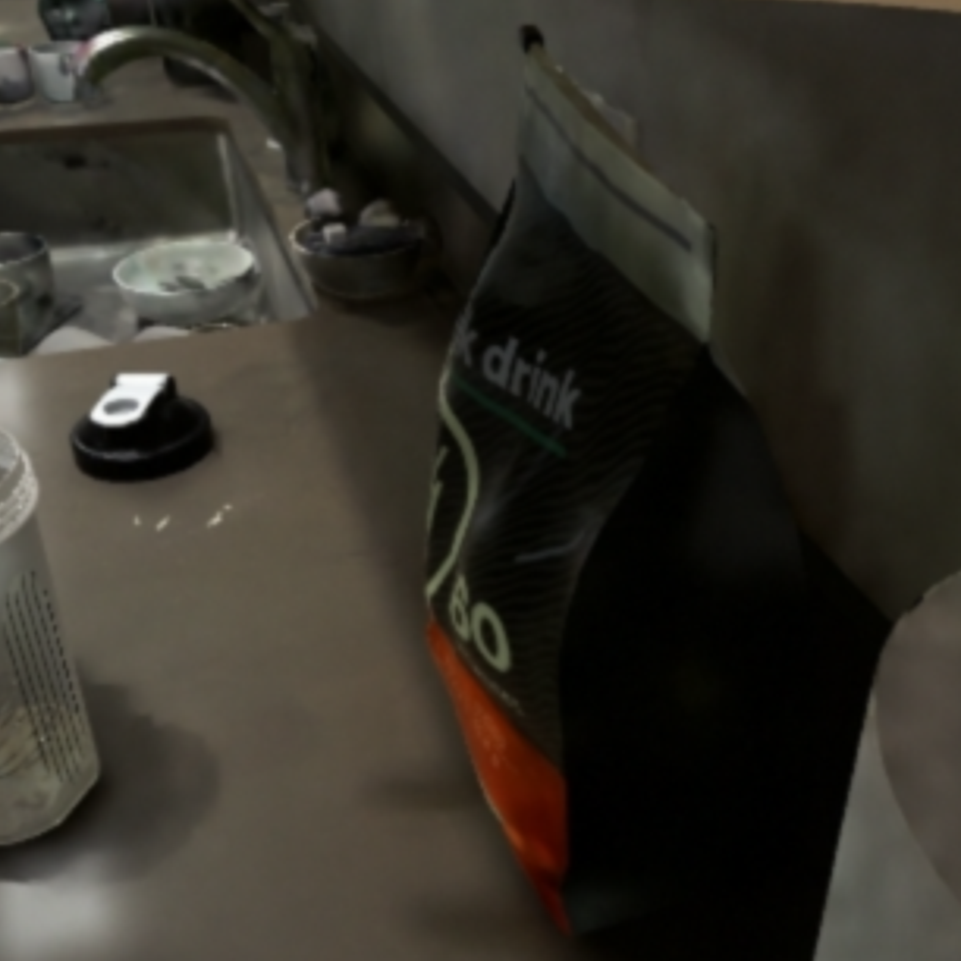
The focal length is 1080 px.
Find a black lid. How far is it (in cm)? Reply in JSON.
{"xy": [155, 434], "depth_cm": 76.7}
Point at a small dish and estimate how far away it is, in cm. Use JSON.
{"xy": [378, 265], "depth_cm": 100.2}
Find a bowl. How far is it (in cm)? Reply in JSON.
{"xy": [149, 268], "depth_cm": 144.7}
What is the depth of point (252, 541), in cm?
71.1
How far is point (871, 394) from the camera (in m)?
0.494
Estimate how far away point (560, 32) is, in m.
0.751
